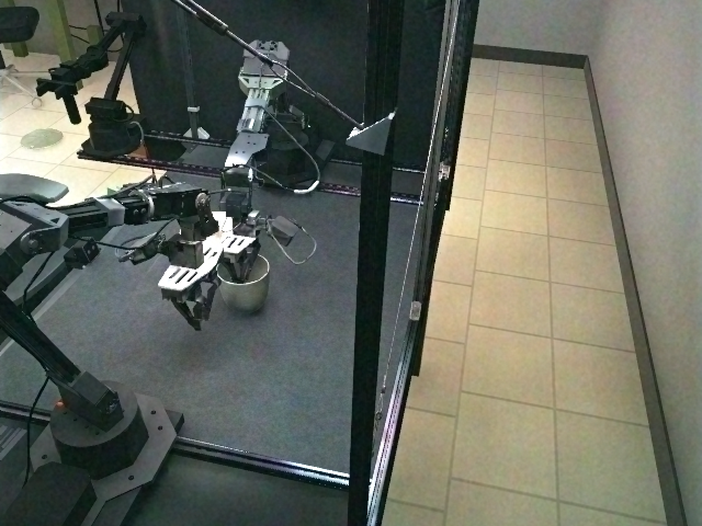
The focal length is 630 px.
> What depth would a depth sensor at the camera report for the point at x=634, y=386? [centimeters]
roughly 218 cm
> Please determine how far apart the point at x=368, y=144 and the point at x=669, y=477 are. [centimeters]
roughly 179 cm
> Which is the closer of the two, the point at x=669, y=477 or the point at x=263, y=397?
the point at x=263, y=397
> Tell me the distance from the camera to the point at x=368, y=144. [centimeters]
roughly 43 cm
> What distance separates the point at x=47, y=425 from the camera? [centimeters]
roughly 100 cm
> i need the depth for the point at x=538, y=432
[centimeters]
roughly 201 cm
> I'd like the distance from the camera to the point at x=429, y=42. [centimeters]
roughly 158 cm
